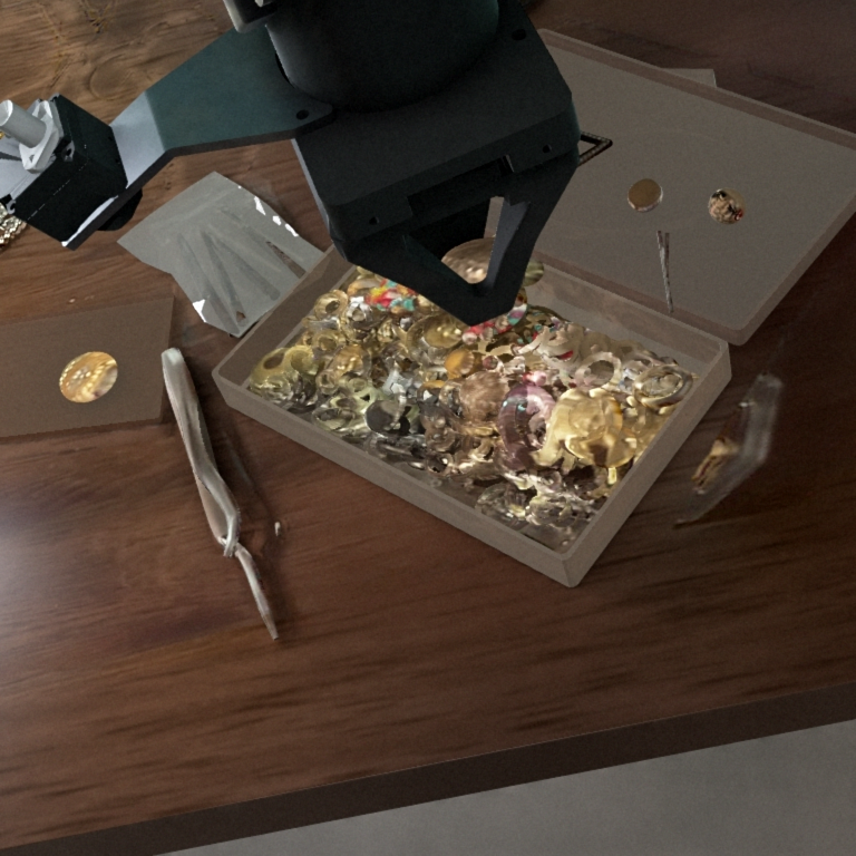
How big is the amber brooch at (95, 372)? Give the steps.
Real span ≈ 2.1 cm
Opposite edges: (61, 390), (115, 363)
Apparent span = √((115 − 61)² + (390 − 363)²) = 60 px
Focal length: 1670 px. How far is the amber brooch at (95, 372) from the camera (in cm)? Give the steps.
Distance = focal length × real span ÷ apparent span = 1670 × 2.1 ÷ 60 = 58.5 cm
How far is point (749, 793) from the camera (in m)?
1.238
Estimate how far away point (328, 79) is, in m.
0.404
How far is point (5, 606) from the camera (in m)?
0.536
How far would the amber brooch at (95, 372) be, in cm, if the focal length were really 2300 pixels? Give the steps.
Distance = focal length × real span ÷ apparent span = 2300 × 2.1 ÷ 60 = 80.5 cm
